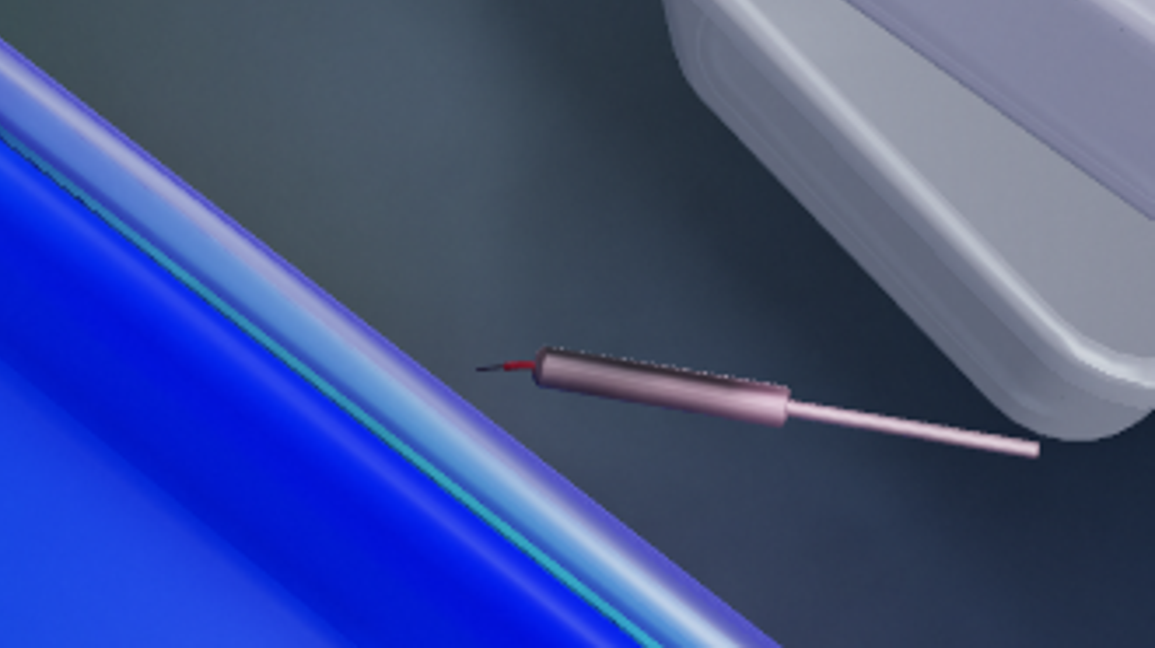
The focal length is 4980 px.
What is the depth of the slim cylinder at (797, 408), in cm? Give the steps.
Real size ≈ 7.6 cm
Endpoints: (510, 360), (1039, 450)
Size in the image = √((1039 - 510)² + (450 - 360)²) = 537 px
Depth = focal length × real size / size in the image = 4980 × 7.6 / 537 = 70.5 cm
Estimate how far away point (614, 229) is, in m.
0.788
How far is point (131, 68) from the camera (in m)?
0.798
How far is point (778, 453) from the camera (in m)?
0.768
